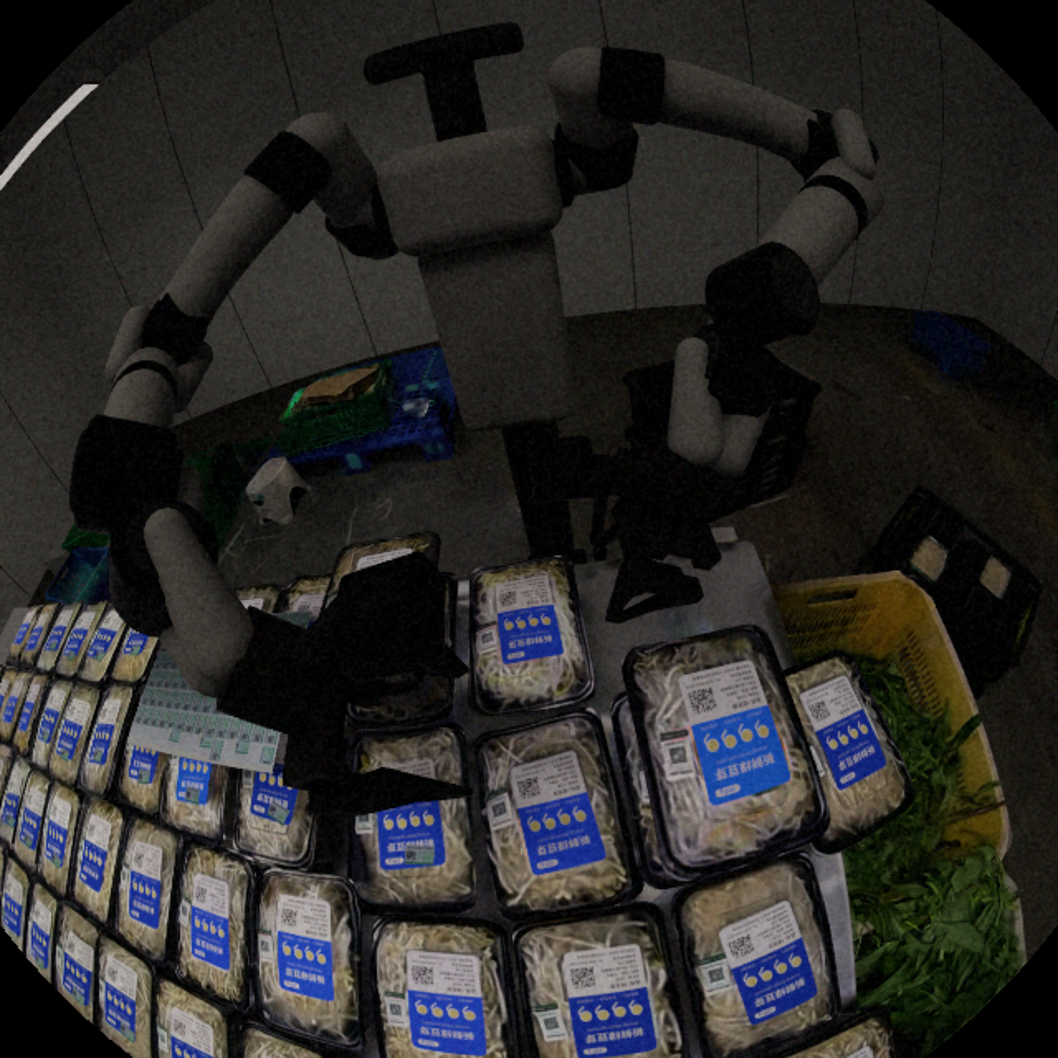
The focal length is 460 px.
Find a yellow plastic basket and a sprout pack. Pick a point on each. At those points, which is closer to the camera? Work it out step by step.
Yellow plastic basket: at (878, 602), depth: about 72.1 cm
Sprout pack: at (536, 597), depth: about 47.7 cm
Compare the depths: 47.7 < 72.1
Closer: sprout pack
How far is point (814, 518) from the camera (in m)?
1.494
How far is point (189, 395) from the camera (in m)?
0.337
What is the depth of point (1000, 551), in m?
0.893
